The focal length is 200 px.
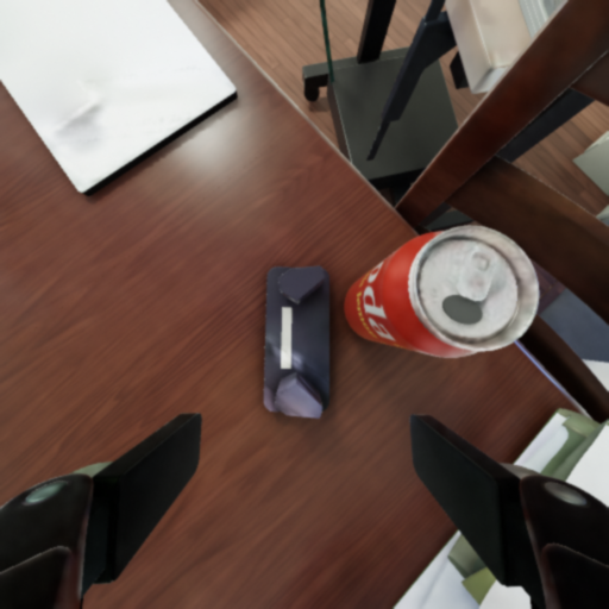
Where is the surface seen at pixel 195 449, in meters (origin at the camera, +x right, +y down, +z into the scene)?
(-0.042, 0.056, 0.079)

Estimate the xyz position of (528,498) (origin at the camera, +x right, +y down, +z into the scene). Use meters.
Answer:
(0.042, 0.037, 0.038)

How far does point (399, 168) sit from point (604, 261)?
0.82 metres

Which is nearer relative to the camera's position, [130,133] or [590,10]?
[590,10]

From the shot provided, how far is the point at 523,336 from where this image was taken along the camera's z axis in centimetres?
26.6

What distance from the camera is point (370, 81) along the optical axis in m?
0.84

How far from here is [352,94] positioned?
2.726 ft

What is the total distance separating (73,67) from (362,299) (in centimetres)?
39.8

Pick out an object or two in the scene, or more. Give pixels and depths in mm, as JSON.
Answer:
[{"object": "red soda can", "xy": [400, 303], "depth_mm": 96}]

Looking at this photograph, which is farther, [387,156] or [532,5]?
[387,156]

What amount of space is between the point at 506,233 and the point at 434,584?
32.3 centimetres

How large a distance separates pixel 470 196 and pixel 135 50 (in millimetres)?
391

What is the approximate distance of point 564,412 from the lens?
19.5cm

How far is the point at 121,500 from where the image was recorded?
47 millimetres

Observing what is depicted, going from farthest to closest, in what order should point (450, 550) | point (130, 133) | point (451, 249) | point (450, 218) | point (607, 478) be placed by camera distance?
point (450, 218) → point (130, 133) → point (450, 550) → point (607, 478) → point (451, 249)

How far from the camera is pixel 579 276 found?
0.618 ft

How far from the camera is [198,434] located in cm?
8.0

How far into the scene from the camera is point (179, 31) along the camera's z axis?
23.0cm
